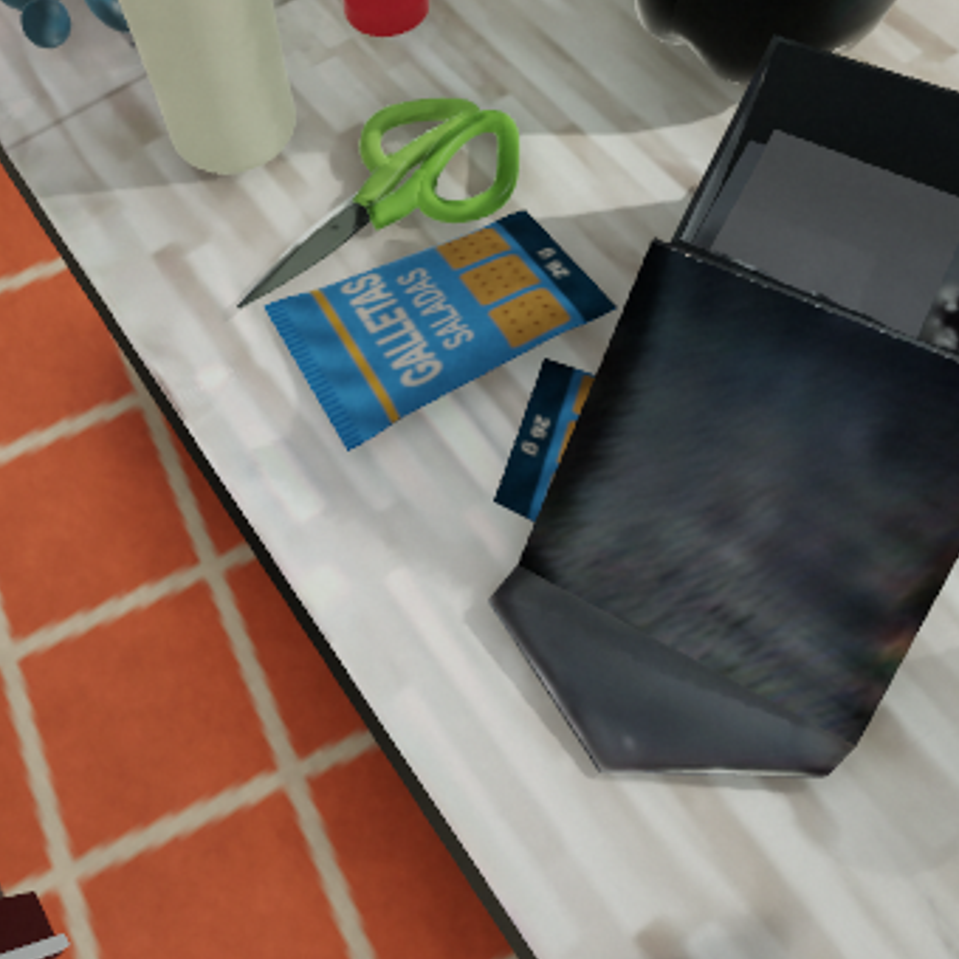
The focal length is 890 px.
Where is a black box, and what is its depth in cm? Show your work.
Pixel: (847, 478)
Edge pixels: (642, 772), (951, 90)
Size in the image = √((951 - 642)² + (772 - 90)²) = 749 px
True size ≈ 23.1 cm
Depth = focal length · true size / size in the image = 890 · 23.1 / 749 = 27.4 cm
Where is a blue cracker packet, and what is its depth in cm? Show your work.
Pixel: (418, 356)
Edge pixels: (305, 378), (558, 244)
Size in the image = √((558 - 305)² + (378 - 244)²) = 286 px
True size ≈ 11.1 cm
Depth = focal length · true size / size in the image = 890 · 11.1 / 286 = 34.5 cm
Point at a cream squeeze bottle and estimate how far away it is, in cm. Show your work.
Pixel: (241, 105)
Edge pixels: (136, 45), (275, 17)
Size in the image = √((275 - 136)² + (45 - 17)²) = 142 px
True size ≈ 5.1 cm
Depth = focal length · true size / size in the image = 890 · 5.1 / 142 = 32.0 cm
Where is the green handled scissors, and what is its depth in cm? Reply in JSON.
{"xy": [393, 204], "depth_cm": 35.0}
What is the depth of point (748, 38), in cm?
33.2
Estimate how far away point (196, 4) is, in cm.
29.5
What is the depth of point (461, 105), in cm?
36.7
